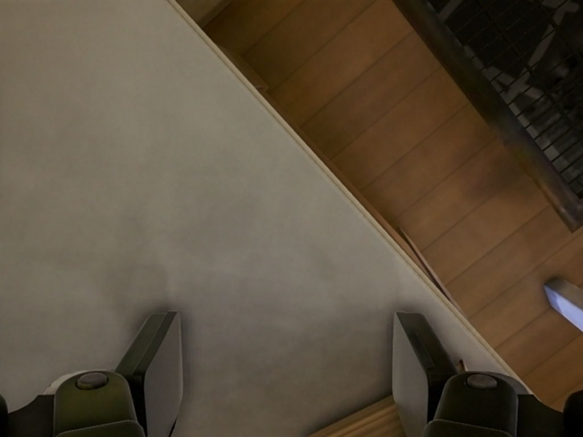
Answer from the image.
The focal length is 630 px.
The spot at (x=25, y=385) appears at a camera distance of 16.3 centimetres.
Relative to the camera, the spot at (x=471, y=329) sits at a depth of 16.4 centimetres.
The spot at (x=471, y=329) and the spot at (x=79, y=251) are 10.2 centimetres apart.
The spot at (x=365, y=297) lies at roughly 15.6 centimetres from the camera.
